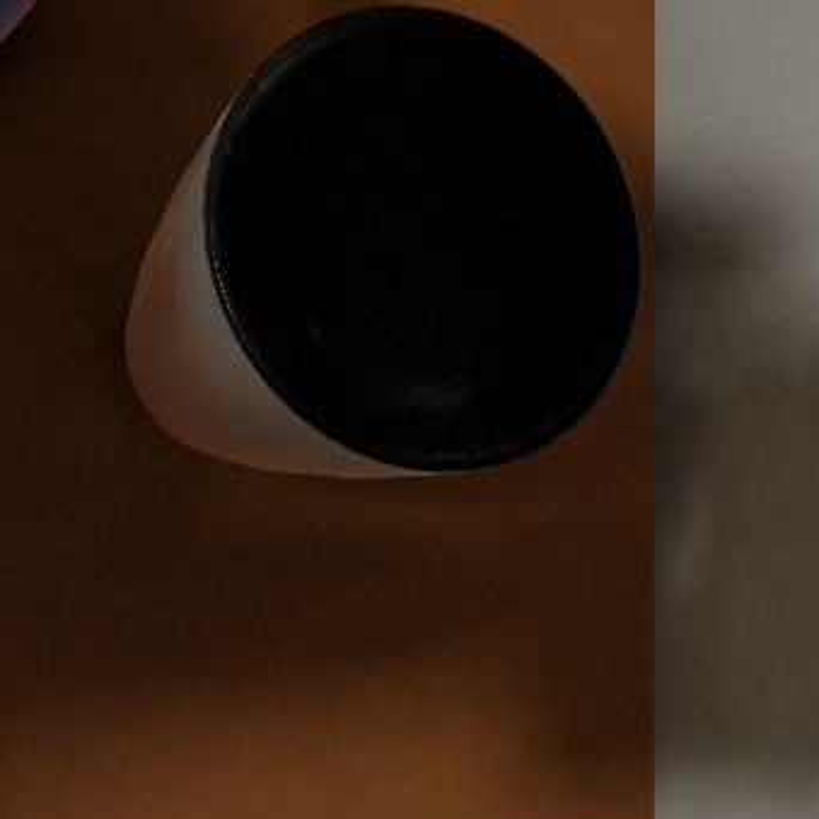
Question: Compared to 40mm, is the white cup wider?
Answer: yes

